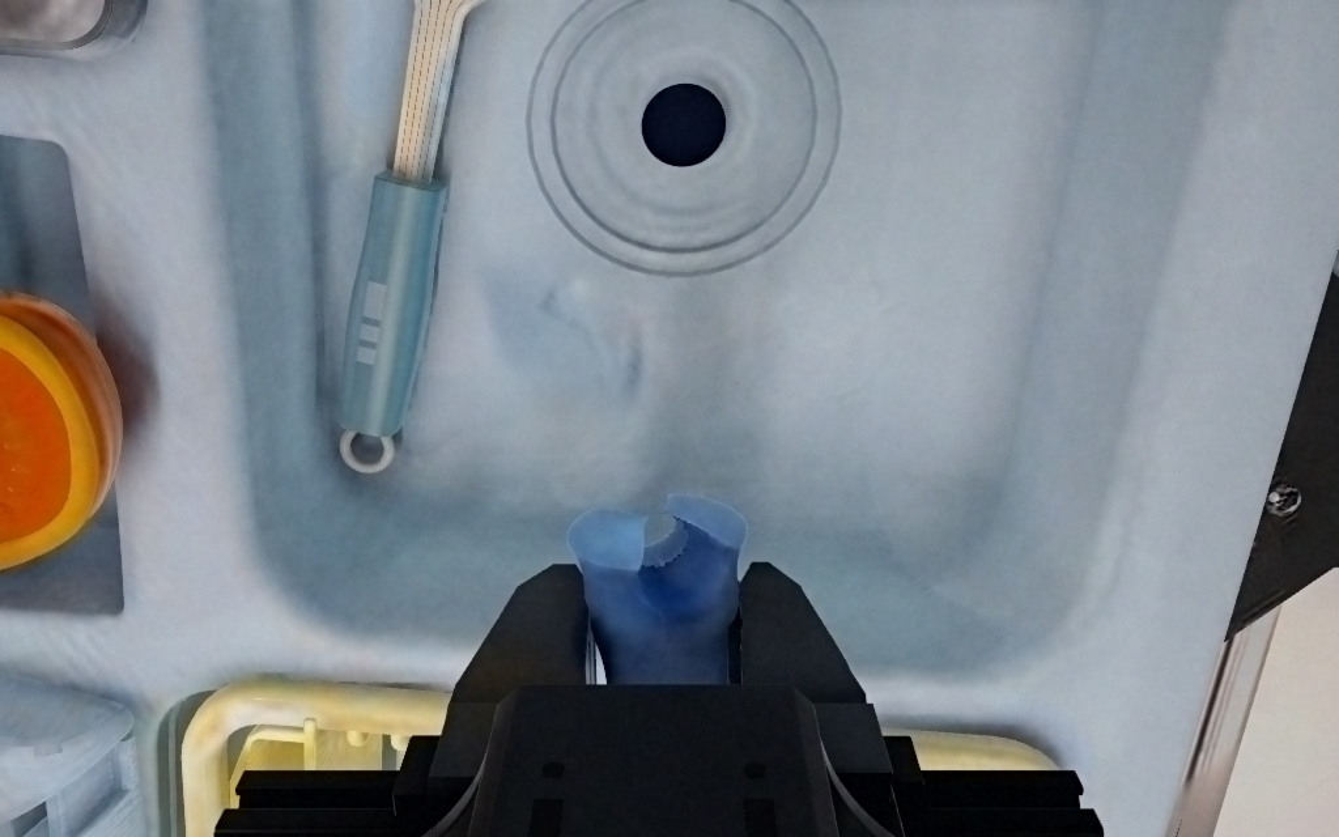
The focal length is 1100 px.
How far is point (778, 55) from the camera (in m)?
0.243
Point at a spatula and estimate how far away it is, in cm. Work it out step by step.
Location: (385, 390)
Endpoints: (366, 226), (437, 239)
Size in the image = sqrt((437 - 366)^2 + (239 - 226)^2) = 72 px
Real size: about 1.6 cm
Distance = focal length * real size / size in the image = 1100 * 1.6 / 72 = 24.4 cm
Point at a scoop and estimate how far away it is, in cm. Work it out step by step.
Location: (693, 577)
Endpoints: (584, 589), (738, 589)
Size in the image = 738 - 584 = 154 px
Real size: about 2.1 cm
Distance = focal length * real size / size in the image = 1100 * 2.1 / 154 = 15.0 cm
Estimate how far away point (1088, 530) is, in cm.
22.4
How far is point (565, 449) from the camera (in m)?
0.271
